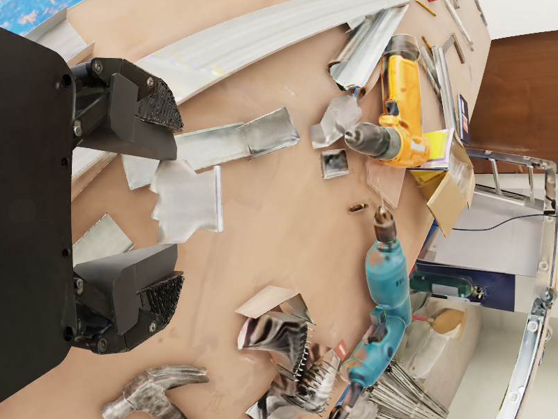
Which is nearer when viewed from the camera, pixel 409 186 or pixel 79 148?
pixel 79 148

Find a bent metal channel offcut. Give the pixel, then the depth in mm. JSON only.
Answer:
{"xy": [264, 140], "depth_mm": 303}

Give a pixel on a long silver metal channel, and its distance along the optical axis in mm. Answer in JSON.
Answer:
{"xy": [197, 70], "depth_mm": 239}

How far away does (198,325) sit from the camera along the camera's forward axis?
284mm

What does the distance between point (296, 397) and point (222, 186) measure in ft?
0.821

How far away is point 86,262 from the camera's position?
0.121 metres

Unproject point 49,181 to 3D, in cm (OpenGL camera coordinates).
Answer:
(-5.7, 0.8, -6.2)

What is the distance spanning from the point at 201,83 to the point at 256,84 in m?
0.094

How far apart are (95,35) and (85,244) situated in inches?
6.86

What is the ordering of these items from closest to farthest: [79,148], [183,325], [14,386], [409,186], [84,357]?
1. [14,386]
2. [79,148]
3. [84,357]
4. [183,325]
5. [409,186]

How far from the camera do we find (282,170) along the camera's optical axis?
34.6cm

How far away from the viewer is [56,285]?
0.207 feet

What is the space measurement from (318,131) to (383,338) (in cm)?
31.0

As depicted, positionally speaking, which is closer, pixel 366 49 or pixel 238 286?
pixel 238 286

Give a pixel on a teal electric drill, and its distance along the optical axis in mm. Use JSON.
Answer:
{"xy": [395, 310], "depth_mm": 434}

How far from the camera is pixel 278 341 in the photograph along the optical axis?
0.280 metres

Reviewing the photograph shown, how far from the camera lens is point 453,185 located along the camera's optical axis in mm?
464

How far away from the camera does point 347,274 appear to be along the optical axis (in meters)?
0.421

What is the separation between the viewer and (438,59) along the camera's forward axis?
1.891 ft

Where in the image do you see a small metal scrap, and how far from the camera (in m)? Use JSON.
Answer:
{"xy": [184, 195], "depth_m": 0.190}

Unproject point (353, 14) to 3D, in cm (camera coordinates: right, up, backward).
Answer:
(10.2, 27.8, -36.7)
